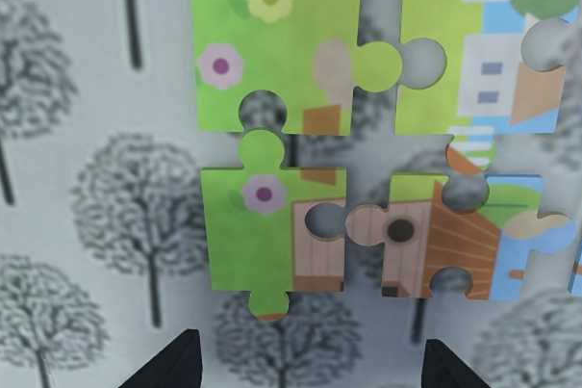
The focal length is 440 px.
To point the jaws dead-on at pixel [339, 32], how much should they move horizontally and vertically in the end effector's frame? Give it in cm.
right 0.5 centimetres, up 7.0 centimetres
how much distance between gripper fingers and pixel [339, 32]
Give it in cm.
approx. 7.8 centimetres
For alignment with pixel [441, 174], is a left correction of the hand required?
nope
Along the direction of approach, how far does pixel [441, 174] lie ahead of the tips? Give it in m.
approx. 0.036 metres
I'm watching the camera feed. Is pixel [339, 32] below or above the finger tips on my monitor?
above
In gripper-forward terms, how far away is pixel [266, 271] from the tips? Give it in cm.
approx. 3.5 centimetres
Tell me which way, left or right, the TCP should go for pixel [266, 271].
left
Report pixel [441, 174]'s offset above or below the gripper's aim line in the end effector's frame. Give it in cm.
up 3.1 centimetres
